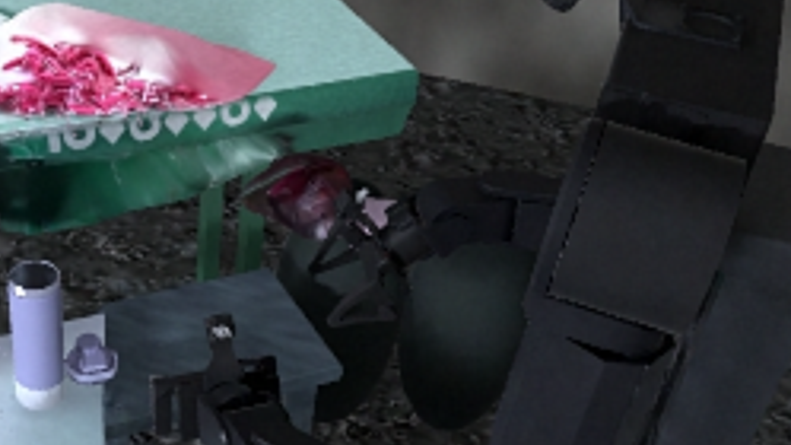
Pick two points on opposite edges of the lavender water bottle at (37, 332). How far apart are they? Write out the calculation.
Physical size ≈ 20.9 cm
Edge pixels: (34, 260), (41, 409)
Size in pixels = √((41 - 34)² + (409 - 260)²) = 149 px
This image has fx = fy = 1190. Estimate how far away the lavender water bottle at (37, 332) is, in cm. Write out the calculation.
Depth = focal length · physical size / size in pixels = 1190 · 20.9 / 149 = 166.9 cm
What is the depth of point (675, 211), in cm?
72.4
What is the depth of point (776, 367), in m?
0.962
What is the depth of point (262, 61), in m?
1.765
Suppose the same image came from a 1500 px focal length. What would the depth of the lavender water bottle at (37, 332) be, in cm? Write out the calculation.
Depth = focal length · physical size / size in pixels = 1500 · 20.9 / 149 = 210.4 cm
